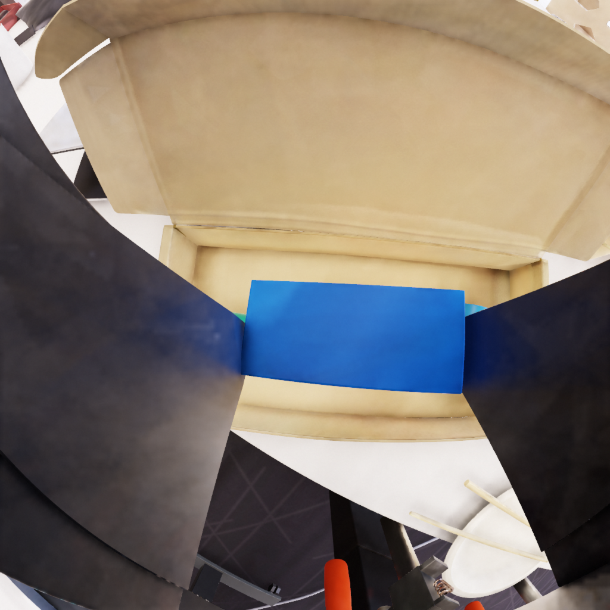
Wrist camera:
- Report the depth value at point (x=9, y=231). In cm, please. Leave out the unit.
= 1.4
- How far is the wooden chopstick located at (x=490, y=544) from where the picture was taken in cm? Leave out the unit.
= 17.8
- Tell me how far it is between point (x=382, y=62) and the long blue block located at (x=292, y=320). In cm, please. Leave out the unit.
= 10.3
